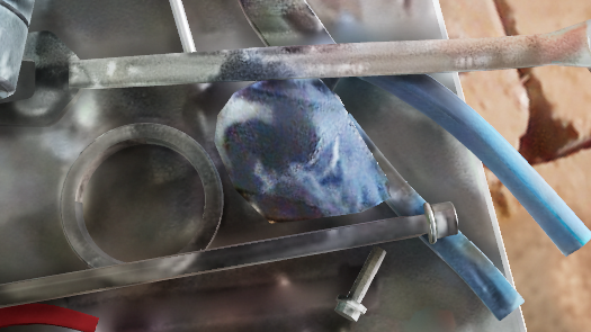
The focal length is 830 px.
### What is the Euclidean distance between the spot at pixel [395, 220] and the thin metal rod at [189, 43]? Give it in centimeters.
11.0 centimetres

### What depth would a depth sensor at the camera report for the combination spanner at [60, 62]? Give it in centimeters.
33.3 centimetres

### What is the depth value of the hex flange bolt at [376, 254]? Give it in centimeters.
32.4 centimetres

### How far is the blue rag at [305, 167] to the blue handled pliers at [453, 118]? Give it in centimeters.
6.1 centimetres

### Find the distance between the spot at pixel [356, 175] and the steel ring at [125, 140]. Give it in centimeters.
9.2 centimetres

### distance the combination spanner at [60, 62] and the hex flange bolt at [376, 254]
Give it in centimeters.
14.7 centimetres

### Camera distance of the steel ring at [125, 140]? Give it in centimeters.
32.8 centimetres

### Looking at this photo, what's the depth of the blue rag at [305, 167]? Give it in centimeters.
31.2 centimetres

